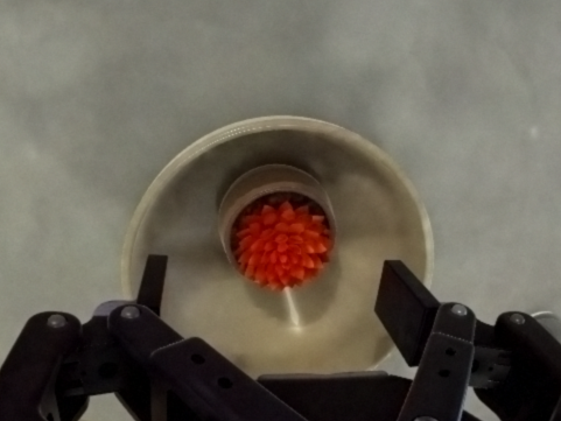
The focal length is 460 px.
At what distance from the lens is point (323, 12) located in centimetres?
24.5

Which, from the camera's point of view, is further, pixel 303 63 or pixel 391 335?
pixel 303 63

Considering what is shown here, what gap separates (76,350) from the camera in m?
0.099

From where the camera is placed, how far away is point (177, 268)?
252 mm

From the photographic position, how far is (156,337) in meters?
0.098

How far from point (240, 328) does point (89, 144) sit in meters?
0.143

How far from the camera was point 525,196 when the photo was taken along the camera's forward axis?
29.6cm

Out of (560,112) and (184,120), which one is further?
(560,112)

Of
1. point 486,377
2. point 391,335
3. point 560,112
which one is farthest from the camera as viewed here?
point 560,112

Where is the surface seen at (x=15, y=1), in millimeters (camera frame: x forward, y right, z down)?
(217, -150, -127)

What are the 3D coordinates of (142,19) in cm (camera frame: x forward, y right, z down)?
(23.3, -7.4, -10.9)

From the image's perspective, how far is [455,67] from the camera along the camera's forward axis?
0.263m

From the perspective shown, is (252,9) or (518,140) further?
(518,140)

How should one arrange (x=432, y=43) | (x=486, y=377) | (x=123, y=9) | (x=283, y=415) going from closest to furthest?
(x=283, y=415) → (x=486, y=377) → (x=123, y=9) → (x=432, y=43)

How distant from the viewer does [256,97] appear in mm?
255

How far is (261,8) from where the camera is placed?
240 millimetres

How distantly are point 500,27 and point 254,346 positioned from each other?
0.255 m

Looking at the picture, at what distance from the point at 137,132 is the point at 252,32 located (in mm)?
88

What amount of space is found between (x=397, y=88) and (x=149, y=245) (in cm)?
17.0

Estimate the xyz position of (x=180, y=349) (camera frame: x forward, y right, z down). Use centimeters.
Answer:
(8.8, -2.0, 2.8)

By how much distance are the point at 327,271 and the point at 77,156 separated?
0.545 feet

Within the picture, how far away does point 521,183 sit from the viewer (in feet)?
0.959

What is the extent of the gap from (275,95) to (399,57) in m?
0.079
